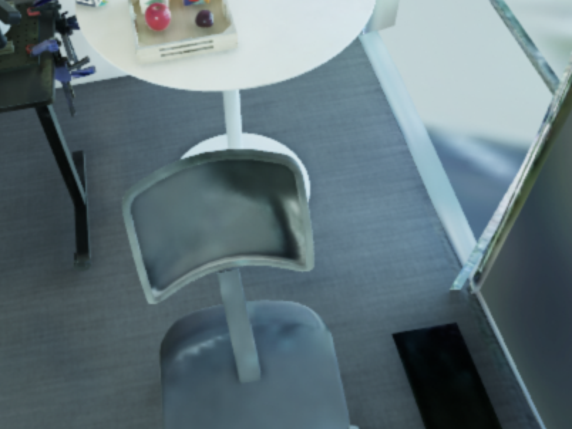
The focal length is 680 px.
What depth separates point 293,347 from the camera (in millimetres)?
1883

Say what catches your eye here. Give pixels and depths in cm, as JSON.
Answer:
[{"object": "chair", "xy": [239, 351], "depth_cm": 181.9}]

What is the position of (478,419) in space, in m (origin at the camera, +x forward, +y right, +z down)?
(2.382, 0.623, 0.671)

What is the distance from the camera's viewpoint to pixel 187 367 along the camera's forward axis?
1839mm

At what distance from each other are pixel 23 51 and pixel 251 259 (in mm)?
921

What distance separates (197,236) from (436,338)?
117.4cm

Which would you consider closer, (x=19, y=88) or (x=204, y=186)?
(x=204, y=186)

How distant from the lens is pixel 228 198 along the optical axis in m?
1.695

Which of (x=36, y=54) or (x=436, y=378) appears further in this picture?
(x=436, y=378)

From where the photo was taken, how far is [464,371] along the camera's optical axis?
2473mm

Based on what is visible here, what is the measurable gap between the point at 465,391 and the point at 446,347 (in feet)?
0.528

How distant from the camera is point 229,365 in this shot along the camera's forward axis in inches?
72.69

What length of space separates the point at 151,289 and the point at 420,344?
1.165m

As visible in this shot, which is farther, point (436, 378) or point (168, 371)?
point (436, 378)

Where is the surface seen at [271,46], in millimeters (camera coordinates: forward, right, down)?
(1859, -41, -467)

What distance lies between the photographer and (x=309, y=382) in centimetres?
182.9

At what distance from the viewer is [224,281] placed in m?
1.815

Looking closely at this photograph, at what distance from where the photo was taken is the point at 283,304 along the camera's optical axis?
6.408ft
